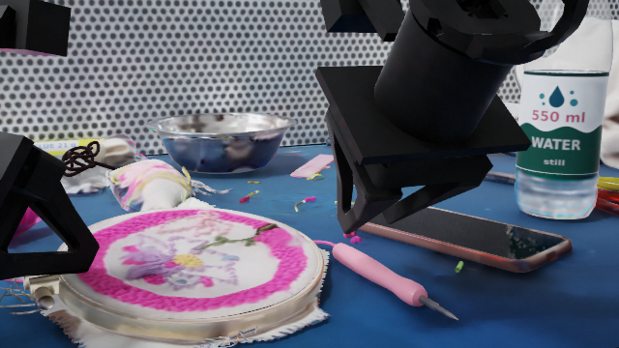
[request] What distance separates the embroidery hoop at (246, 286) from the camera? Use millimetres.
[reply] 389mm.
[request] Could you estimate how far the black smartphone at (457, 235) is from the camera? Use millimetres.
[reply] 500mm.
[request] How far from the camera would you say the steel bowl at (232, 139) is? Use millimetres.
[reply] 721mm.
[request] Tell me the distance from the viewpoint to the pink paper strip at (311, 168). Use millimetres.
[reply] 774mm.
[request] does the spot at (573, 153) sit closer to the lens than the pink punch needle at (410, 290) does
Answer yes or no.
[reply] No.
